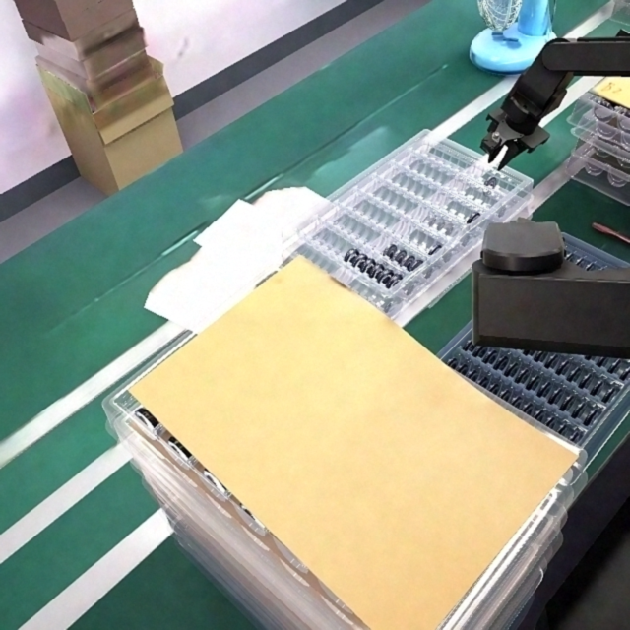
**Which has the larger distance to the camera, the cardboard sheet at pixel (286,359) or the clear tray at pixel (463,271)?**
clear tray

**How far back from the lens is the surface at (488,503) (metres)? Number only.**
0.63

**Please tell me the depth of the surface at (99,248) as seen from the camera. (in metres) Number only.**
1.44

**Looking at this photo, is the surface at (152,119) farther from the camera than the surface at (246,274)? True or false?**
true

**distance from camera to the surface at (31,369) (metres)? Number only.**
1.25

